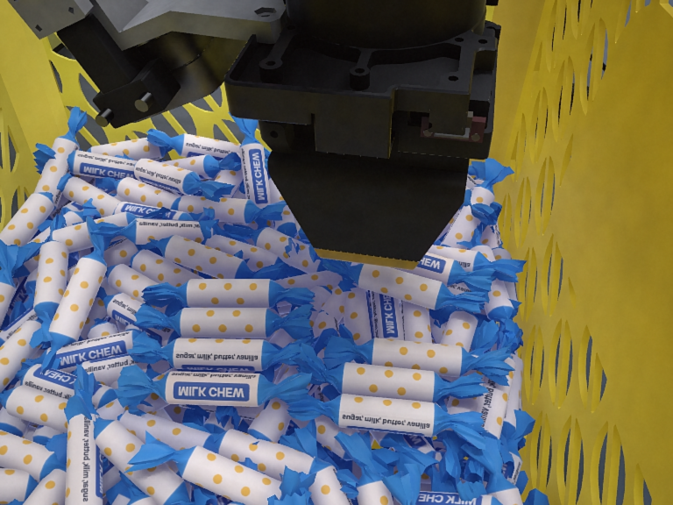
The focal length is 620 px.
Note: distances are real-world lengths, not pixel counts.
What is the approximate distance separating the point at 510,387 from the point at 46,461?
0.17 m

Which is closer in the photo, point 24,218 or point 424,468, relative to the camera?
point 424,468

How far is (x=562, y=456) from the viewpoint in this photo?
226mm

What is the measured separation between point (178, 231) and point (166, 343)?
0.05m

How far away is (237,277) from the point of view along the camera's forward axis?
10.85 inches

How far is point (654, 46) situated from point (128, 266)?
0.22 m

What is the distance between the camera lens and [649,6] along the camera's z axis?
0.19 metres

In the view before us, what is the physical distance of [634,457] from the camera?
0.17 m

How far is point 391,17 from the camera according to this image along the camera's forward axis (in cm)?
15.3

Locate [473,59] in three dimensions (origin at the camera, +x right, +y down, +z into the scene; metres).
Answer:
(0.034, -0.048, 0.155)

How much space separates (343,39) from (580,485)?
0.713 ft

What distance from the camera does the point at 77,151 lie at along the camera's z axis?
12.31 inches

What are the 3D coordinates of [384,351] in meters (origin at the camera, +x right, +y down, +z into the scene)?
(0.018, 0.038, 0.239)

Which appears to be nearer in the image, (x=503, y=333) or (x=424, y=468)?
(x=424, y=468)

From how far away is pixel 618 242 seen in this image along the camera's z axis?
0.19m

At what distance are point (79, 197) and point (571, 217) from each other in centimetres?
22.8

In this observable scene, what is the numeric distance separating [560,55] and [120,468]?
0.772ft

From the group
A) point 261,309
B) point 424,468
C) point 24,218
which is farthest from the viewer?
point 24,218

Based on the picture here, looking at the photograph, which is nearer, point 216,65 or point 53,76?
point 216,65

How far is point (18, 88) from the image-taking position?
320 mm

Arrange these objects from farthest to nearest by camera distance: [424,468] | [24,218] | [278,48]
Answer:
[24,218], [424,468], [278,48]

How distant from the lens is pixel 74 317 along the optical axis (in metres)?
0.26

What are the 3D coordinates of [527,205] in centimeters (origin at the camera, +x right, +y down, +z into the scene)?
(8.8, -2.2, 28.6)
